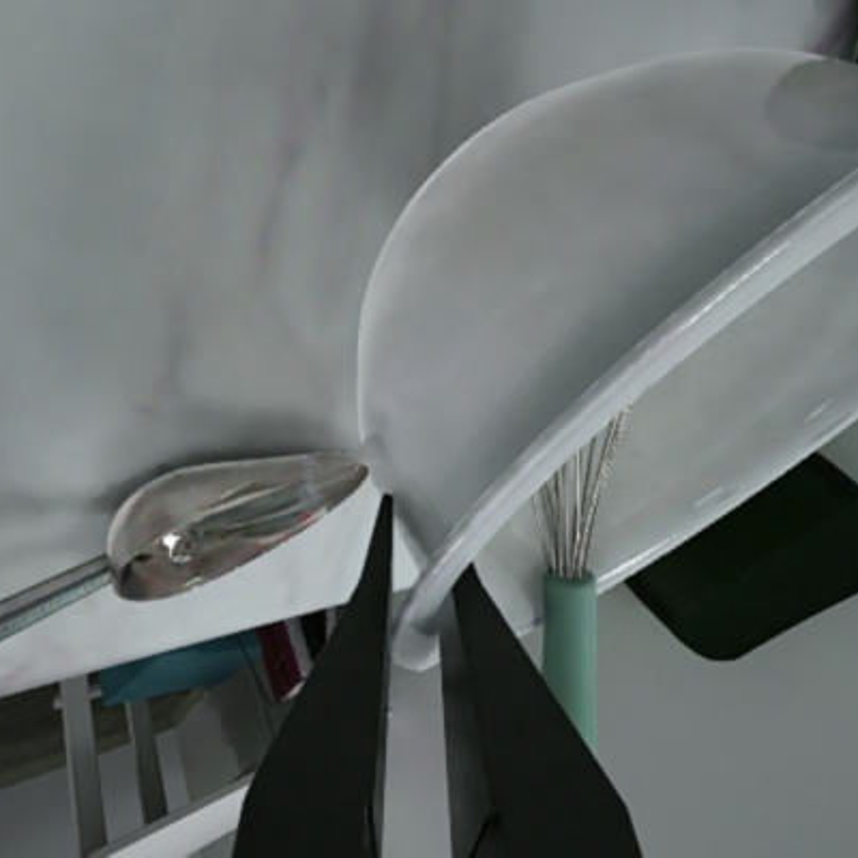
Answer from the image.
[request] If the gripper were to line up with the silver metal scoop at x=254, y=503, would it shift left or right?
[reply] left
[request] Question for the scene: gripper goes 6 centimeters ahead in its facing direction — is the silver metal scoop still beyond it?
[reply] yes
